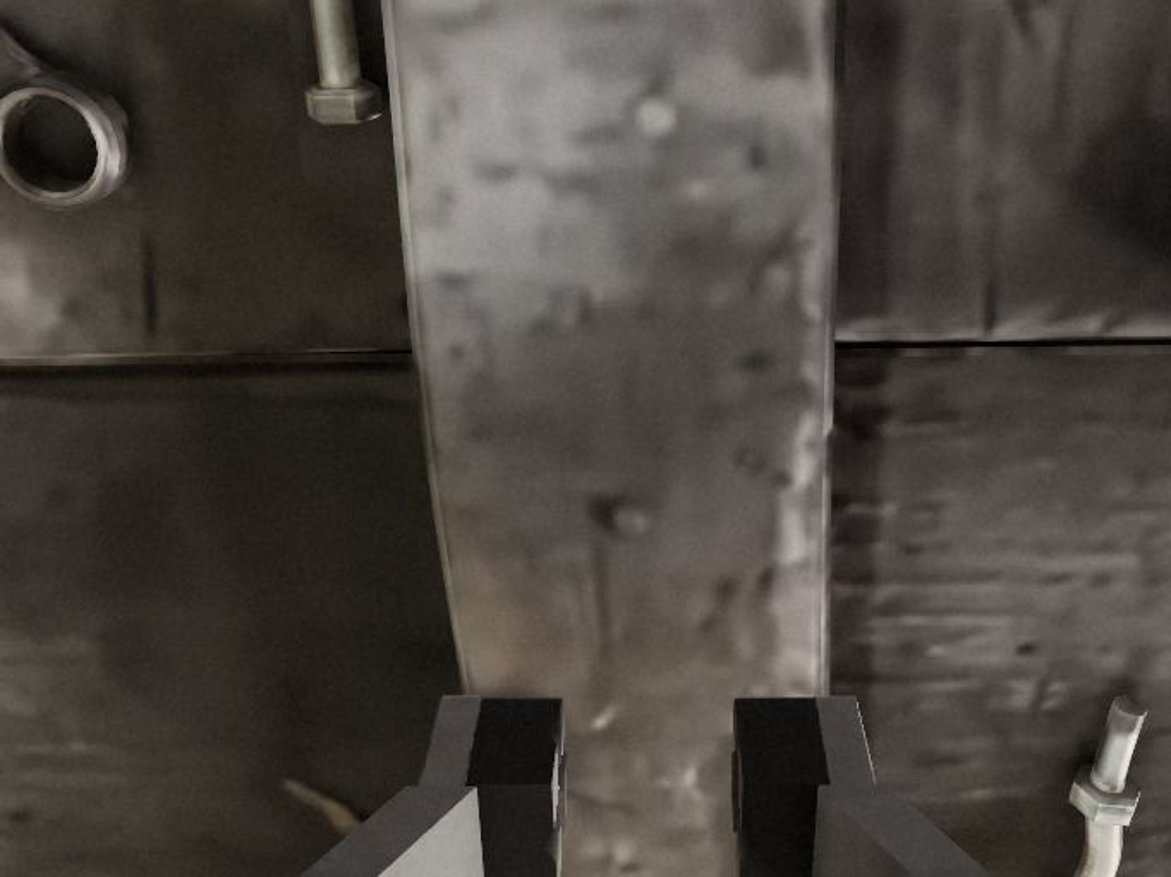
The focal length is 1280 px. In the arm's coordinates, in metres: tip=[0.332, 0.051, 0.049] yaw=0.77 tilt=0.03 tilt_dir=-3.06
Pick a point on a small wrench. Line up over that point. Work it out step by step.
Small wrench: pixel (110, 172)
Where the gripper would land: (660, 482)
Error right in the picture ≈ -0.091 m
Error up in the picture ≈ 0.050 m
Picture right, in the arm's axes = (cos(yaw), sin(yaw)) = (cos(0.77), sin(0.77)) = (0.718, 0.696)
Picture up, in the arm's axes = (-sin(yaw), cos(yaw)) = (-0.696, 0.718)
Move = error right × picture right + error up × picture up = -0.091 × (0.718, 0.696) + 0.050 × (-0.696, 0.718) = (-0.100, -0.027) m
Target = tip + move = (0.332, 0.051) + (-0.100, -0.027) = (0.232, 0.024) m
Distance to move = √((-0.100)² + (-0.027)²) = 0.104 m
Lined up before moving (within 0.02 m)? 0.104 ≥ 0.02, so no
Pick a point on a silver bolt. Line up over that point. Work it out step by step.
Silver bolt: pixel (1111, 800)
Where the gripper would land: (660, 482)
Error right in the picture ≈ 0.091 m
Error up in the picture ≈ -0.077 m
Picture right, in the arm's axes = (cos(yaw), sin(yaw)) = (cos(0.77), sin(0.77)) = (0.718, 0.696)
Picture up, in the arm's axes = (-sin(yaw), cos(yaw)) = (-0.696, 0.718)
Move = error right × picture right + error up × picture up = 0.091 × (0.718, 0.696) + (-0.077) × (-0.696, 0.718) = (0.119, 0.008) m
Target = tip + move = (0.332, 0.051) + (0.119, 0.008) = (0.451, 0.059) m
Distance to move = √(0.119² + 0.008²) = 0.119 m
Lined up before moving (within 0.02 m)? 0.119 ≥ 0.02, so no
